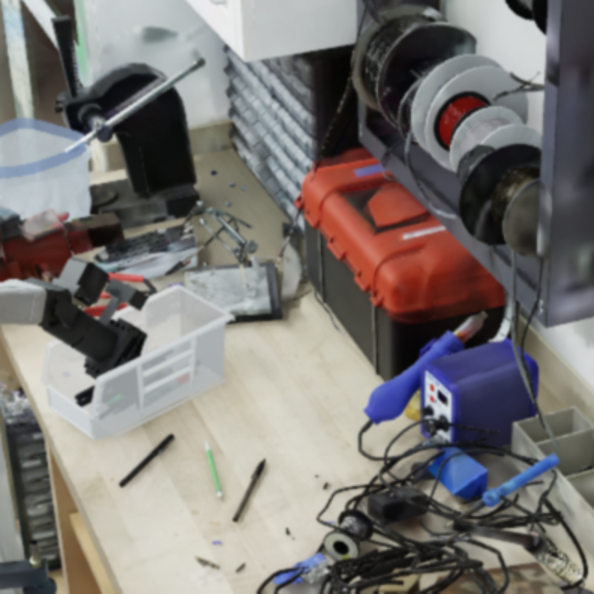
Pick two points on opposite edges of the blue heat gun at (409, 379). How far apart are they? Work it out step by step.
Real size: about 24.5 cm
Opposite edges: (361, 428), (474, 315)
Size in pixels = sqrt((474 - 361)^2 + (428 - 315)^2) = 160 px
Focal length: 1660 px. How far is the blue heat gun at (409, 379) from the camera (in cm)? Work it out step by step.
Distance = focal length * real size / size in pixels = 1660 * 24.5 / 160 = 254.2 cm
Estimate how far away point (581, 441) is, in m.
2.465
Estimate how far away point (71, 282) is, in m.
2.488
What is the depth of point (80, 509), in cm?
244.5
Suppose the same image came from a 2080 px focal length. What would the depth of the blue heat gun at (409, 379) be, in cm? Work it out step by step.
Distance = focal length * real size / size in pixels = 2080 * 24.5 / 160 = 318.5 cm
